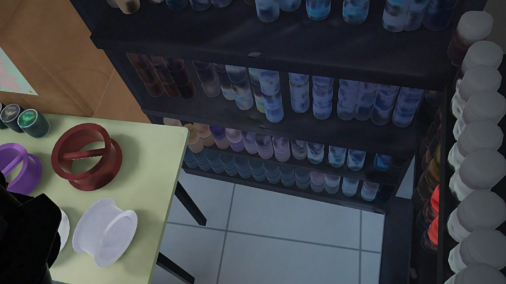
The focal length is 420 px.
(1) Teleop here, how wide is the dark grey cylinder at (34, 124) so I can set the jaws?
Solution: About 5.8 centimeters
(2) Range to the red plastic reel at (70, 151)?
Solution: About 103.9 centimeters
(3) How wide is the red plastic reel at (70, 151)?
Solution: About 16.3 centimeters
(4) Need the dark grey cylinder at (34, 124)'s length.
Solution: About 8.3 centimeters
(5) If I'm looking through this camera, how far away is the dark grey cylinder at (34, 124)?
Solution: About 106.9 centimeters
(6) Estimate how far the dark grey cylinder at (34, 124) lies from the red plastic reel at (70, 151) in the physical scene.
Solution: About 12.4 centimeters
